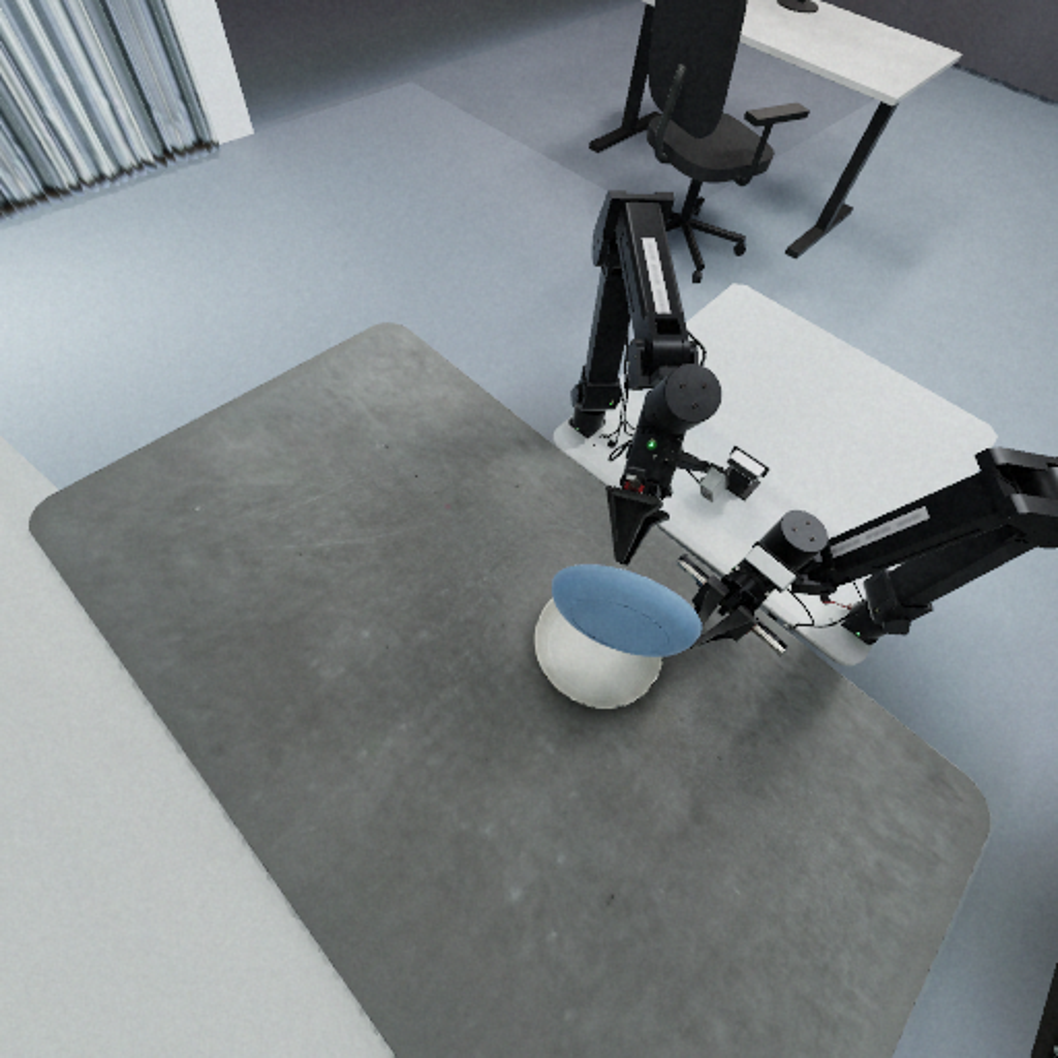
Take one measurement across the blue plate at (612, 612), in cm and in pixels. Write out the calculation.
Real size ≈ 18.9 cm
Edges: (551, 586), (700, 636)
Size in pixels = √((700 - 551)² + (636 - 586)²) = 157 px
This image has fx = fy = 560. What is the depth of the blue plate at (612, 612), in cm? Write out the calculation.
Distance from the camera = focal length · real size / size in pixels = 560 · 18.9 / 157 = 67.4 cm
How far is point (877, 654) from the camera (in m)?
1.745
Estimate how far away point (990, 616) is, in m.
1.852
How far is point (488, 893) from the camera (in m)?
0.703
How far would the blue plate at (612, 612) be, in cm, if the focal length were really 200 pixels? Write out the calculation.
Distance from the camera = focal length · real size / size in pixels = 200 · 18.9 / 157 = 24.1 cm
